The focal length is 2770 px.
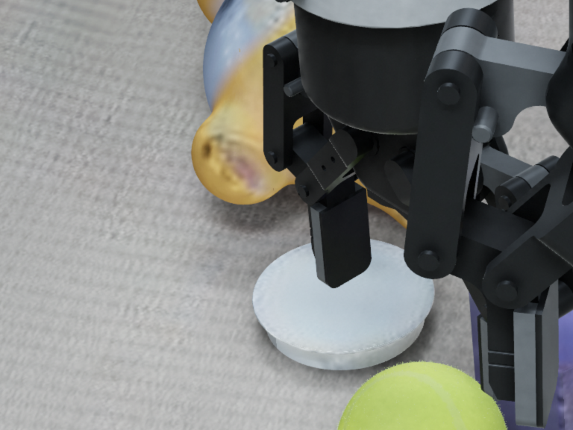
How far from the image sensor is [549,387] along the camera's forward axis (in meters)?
0.660

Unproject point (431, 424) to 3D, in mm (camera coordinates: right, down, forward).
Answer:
(54, 78, 1034)

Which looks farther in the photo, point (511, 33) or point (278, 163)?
point (278, 163)

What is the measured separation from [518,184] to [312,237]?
0.485 feet

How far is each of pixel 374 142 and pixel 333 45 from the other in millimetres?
66

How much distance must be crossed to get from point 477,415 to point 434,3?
0.671 ft

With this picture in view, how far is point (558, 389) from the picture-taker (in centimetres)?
104.3

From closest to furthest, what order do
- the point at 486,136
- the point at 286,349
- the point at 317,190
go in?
1. the point at 486,136
2. the point at 317,190
3. the point at 286,349

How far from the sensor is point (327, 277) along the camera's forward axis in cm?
105.4

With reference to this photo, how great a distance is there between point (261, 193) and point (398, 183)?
0.241 m

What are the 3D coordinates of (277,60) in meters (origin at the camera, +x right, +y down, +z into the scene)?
(-0.003, -0.056, 1.009)

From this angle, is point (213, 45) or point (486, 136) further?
point (213, 45)

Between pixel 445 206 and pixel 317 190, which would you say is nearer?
pixel 445 206

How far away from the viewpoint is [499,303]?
635 millimetres

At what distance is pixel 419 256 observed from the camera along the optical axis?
0.630 meters

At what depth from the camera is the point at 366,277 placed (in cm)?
117.9

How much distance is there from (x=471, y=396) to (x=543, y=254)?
1.404 feet

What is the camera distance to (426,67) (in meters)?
0.921

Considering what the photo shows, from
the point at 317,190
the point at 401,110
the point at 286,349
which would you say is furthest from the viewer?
the point at 286,349

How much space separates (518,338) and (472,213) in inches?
1.22

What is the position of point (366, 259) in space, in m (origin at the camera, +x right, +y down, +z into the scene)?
(0.031, 0.017, 1.065)

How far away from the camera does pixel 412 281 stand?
46.26 inches

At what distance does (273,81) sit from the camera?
3.341 ft
